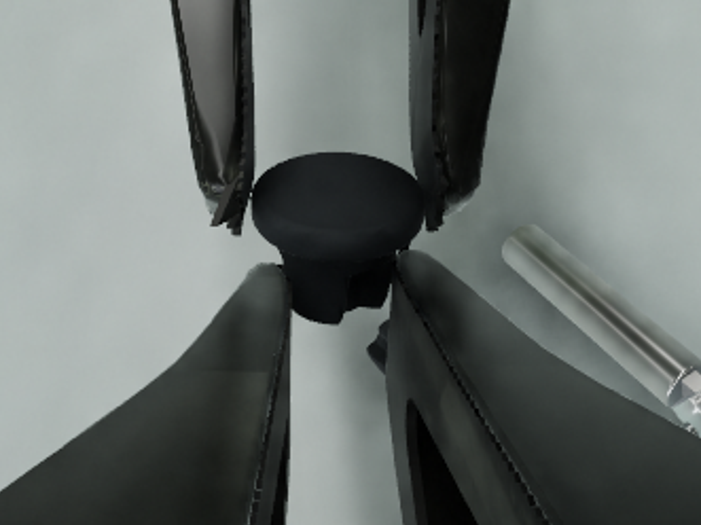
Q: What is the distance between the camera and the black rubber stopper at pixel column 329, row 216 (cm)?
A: 9.0 centimetres
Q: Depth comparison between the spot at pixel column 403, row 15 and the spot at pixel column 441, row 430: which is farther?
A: The spot at pixel column 403, row 15
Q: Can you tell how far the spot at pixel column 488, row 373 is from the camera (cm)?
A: 6.5 centimetres
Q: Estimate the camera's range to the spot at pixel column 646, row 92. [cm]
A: 22.5 centimetres
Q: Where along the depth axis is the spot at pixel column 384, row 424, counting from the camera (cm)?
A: 20.2 centimetres
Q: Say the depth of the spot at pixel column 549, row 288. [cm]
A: 19.4 centimetres
